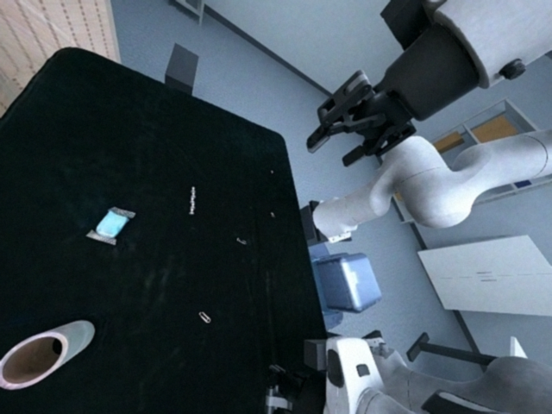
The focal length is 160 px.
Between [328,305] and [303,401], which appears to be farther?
[328,305]

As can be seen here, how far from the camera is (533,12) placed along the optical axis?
0.11 metres

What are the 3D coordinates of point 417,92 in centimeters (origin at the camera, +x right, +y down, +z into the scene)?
(14.0, -11.3, 15.8)

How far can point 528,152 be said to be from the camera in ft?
1.10

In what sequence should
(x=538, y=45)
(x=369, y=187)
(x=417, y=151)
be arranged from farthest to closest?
(x=369, y=187) → (x=417, y=151) → (x=538, y=45)

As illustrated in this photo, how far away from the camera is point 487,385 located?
0.29 metres

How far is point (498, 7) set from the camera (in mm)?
112

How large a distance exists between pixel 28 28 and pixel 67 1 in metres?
0.17

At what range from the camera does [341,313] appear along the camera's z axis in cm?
107.9

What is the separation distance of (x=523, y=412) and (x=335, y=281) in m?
0.43

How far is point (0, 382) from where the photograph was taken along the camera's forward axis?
0.16 meters

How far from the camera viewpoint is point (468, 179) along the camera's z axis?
0.35 meters

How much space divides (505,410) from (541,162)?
467 mm

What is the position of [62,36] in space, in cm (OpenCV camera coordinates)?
(-82.9, -66.1, 62.1)

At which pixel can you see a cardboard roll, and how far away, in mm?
(30,367), 189 mm

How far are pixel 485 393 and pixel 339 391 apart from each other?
1.139 feet

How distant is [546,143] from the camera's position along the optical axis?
332mm

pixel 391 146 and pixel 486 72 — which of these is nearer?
pixel 486 72
